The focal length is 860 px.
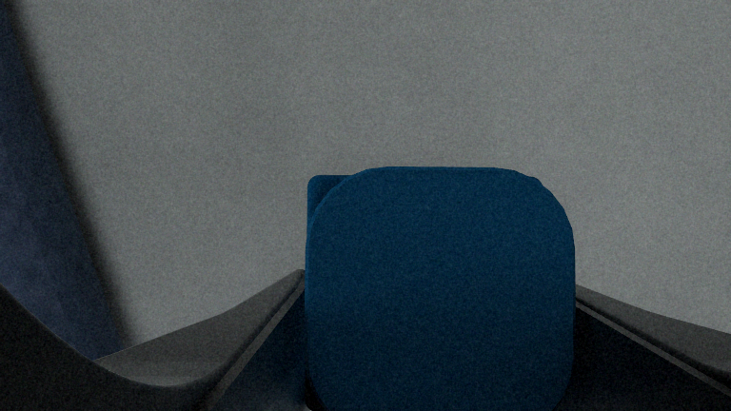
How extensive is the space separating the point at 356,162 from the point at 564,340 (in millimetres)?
102

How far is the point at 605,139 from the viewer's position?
190 millimetres

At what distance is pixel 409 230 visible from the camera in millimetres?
93

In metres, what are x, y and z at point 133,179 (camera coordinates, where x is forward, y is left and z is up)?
(0.188, 0.051, 0.006)

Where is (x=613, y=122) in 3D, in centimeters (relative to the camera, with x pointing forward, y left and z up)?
(19.0, -5.5, 1.9)

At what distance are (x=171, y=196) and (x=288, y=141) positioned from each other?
0.03 m

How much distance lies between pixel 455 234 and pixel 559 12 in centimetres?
11.3

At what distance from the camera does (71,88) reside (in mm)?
188

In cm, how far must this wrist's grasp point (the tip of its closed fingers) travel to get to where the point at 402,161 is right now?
6.3

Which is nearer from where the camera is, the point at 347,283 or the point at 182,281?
the point at 347,283

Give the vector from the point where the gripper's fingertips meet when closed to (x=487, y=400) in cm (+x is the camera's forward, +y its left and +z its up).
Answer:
(-3.9, -0.6, -0.8)

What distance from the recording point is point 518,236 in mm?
93

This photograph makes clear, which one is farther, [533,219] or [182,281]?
[182,281]

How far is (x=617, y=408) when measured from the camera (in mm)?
84

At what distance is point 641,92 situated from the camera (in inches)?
7.50

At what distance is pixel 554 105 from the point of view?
190 millimetres

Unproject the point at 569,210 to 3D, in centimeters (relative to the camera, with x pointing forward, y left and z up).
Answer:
(19.0, -4.5, -0.1)

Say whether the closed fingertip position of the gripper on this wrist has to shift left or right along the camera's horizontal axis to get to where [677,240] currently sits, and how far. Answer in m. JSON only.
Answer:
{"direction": "right", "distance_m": 0.063}

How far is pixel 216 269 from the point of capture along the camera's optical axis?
0.617 feet

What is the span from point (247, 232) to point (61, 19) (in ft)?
0.20

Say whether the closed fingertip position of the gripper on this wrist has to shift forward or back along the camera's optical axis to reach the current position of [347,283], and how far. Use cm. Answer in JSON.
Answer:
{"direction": "back", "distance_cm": 3.8}

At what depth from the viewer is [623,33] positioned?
0.626 ft

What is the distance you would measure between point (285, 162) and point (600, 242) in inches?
2.83

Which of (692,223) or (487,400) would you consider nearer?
(487,400)

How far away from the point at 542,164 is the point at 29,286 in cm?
11.0
